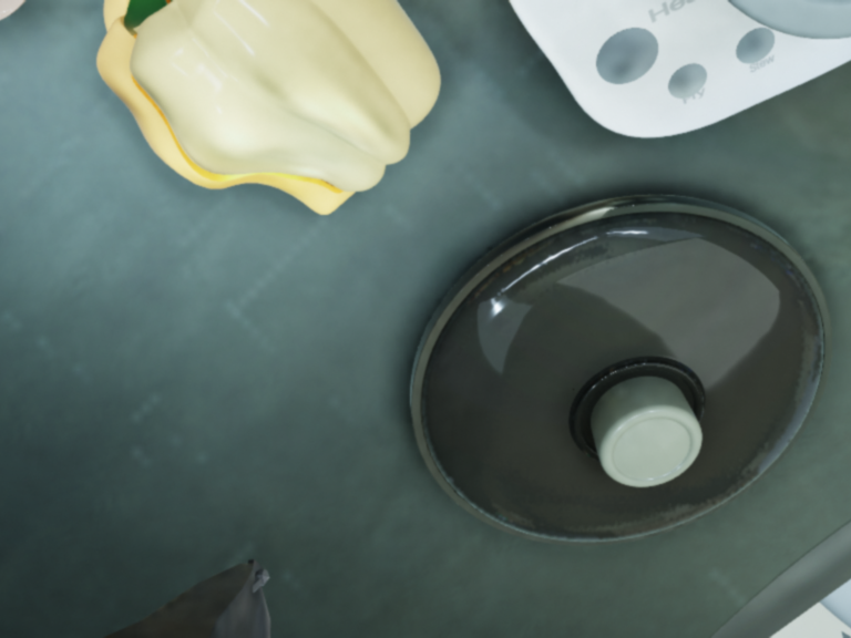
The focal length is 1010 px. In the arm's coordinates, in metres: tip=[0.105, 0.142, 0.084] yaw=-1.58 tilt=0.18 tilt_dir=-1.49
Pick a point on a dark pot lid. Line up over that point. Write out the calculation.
Dark pot lid: pixel (615, 435)
Where the gripper would land: (440, 86)
Offset right in the picture ≈ 0.036 m
Offset up in the picture ≈ -0.079 m
Picture right, in the arm's axes = (cos(yaw), sin(yaw)) = (cos(-1.58), sin(-1.58)) = (-0.009, -1.000)
Picture up, in the arm's axes = (-sin(yaw), cos(yaw)) = (1.000, -0.009)
Move = offset right × picture right + offset up × picture up = 0.036 × (-0.009, -1.000) + (-0.079) × (1.000, -0.009) = (-0.079, -0.035) m
New position = tip + move = (0.105, 0.142) + (-0.079, -0.035) = (0.026, 0.107) m
Distance to move = √((-0.079)² + (-0.035)²) = 0.086 m
Lined up to begin with (within 0.02 m)? 0.086 ≥ 0.02, so no
